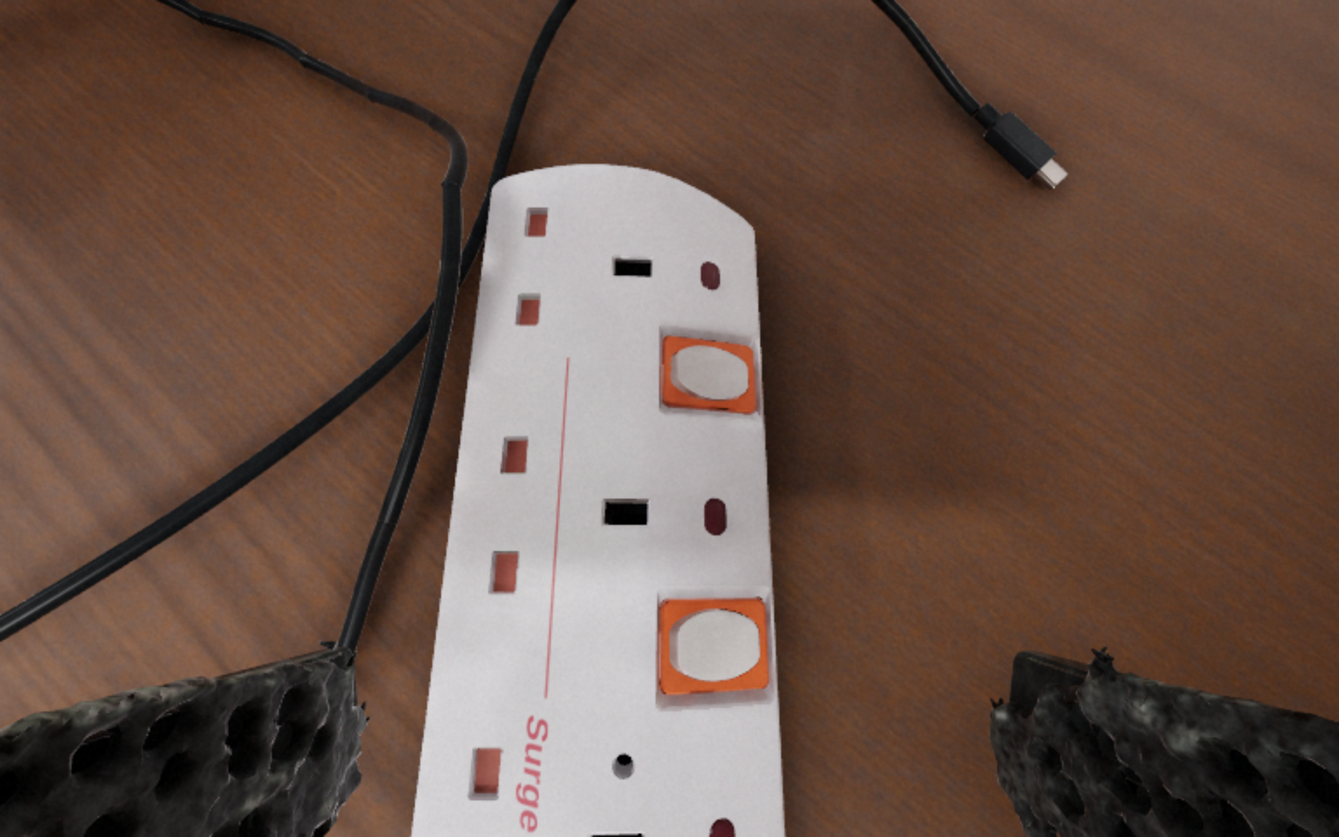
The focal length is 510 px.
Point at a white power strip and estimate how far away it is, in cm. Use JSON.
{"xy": [576, 497], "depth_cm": 9.8}
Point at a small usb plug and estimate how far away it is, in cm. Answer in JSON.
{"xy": [1010, 133], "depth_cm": 15.6}
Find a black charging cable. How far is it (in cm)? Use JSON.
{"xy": [428, 389], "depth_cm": 10.1}
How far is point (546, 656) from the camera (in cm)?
9.0
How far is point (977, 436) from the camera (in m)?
0.135
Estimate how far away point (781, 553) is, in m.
0.124
